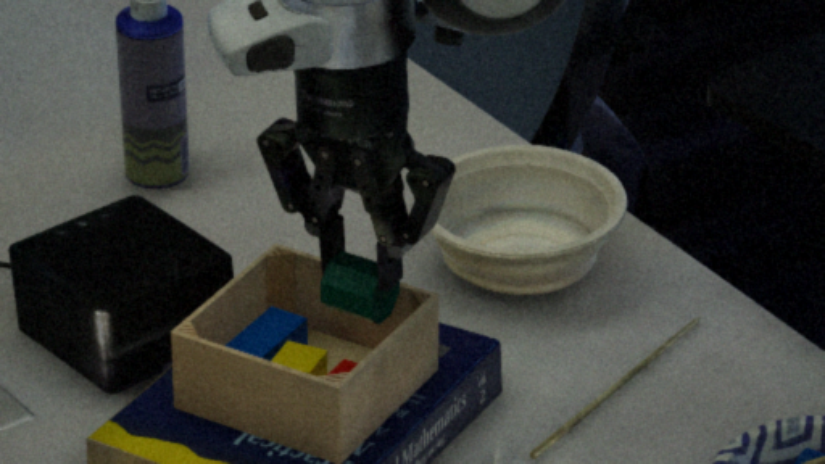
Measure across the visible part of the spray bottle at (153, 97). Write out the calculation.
True size ≈ 5.1 cm
Opposite edges: (119, 99), (186, 96)
Apparent size = √((186 − 119)² + (99 − 96)²) = 67 px
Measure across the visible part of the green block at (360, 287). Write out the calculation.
True size ≈ 5.2 cm
Opposite edges: (324, 275), (396, 299)
Apparent size = √((396 − 324)² + (299 − 275)²) = 76 px
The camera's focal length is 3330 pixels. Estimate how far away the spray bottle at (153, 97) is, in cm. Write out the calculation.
Distance from the camera = focal length × true size ÷ apparent size = 3330 × 5.1 ÷ 67 = 253.5 cm
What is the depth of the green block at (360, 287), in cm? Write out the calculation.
Distance from the camera = focal length × true size ÷ apparent size = 3330 × 5.2 ÷ 76 = 227.8 cm
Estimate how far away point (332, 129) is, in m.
2.132
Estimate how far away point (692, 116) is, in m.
4.176
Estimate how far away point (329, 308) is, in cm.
229.5
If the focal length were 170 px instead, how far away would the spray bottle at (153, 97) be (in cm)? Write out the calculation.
Distance from the camera = focal length × true size ÷ apparent size = 170 × 5.1 ÷ 67 = 12.9 cm
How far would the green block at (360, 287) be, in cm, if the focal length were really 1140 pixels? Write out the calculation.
Distance from the camera = focal length × true size ÷ apparent size = 1140 × 5.2 ÷ 76 = 78.0 cm
